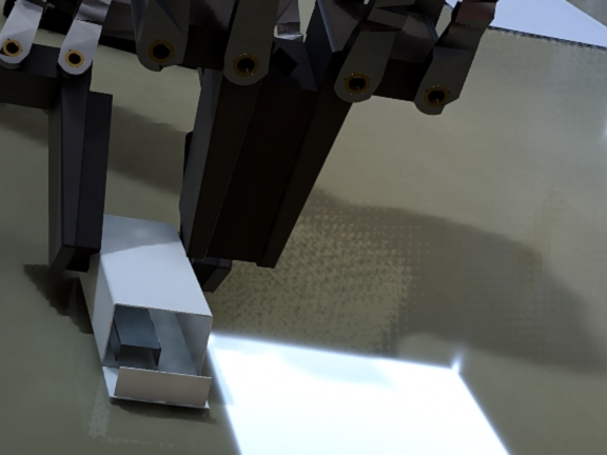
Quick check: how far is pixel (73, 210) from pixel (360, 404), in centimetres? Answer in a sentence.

A straight line from pixel (73, 210) to pixel (360, 404) would be 10.7 cm long.

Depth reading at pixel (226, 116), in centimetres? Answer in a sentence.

The camera depth at pixel (226, 116) is 40.2 cm.

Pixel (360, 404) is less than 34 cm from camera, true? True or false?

false

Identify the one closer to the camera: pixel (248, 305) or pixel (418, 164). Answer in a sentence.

Between pixel (248, 305) and pixel (418, 164), the one closer to the camera is pixel (248, 305).

